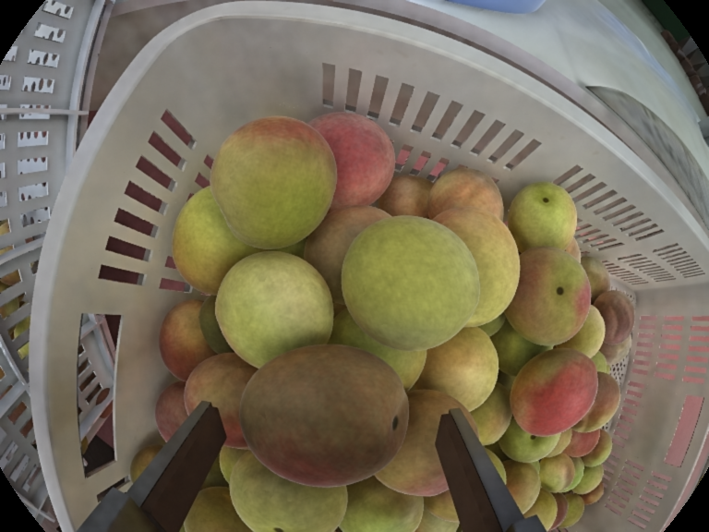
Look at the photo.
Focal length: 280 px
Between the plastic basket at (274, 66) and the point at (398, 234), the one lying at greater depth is the plastic basket at (274, 66).
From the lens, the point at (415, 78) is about 111mm away.
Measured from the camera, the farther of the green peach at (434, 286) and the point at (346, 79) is the point at (346, 79).
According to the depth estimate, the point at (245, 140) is 88mm from the camera.
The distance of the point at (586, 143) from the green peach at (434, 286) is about 128mm.
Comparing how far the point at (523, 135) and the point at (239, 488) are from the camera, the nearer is the point at (239, 488).
